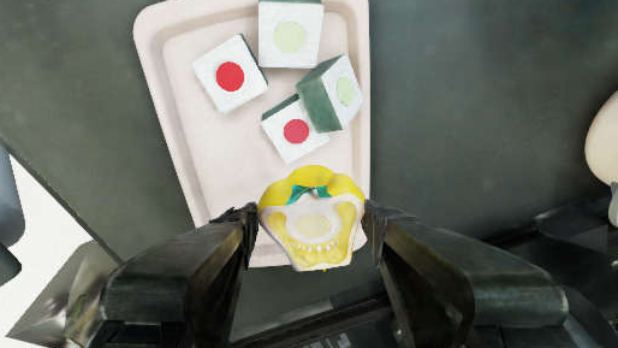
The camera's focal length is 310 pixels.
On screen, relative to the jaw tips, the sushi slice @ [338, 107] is higher.
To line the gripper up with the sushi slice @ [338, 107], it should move 2.0 centimeters to the right and 2.6 centimeters up.
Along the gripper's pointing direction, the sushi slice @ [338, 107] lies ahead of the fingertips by 7.3 centimeters.
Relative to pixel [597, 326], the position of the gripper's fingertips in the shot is higher.
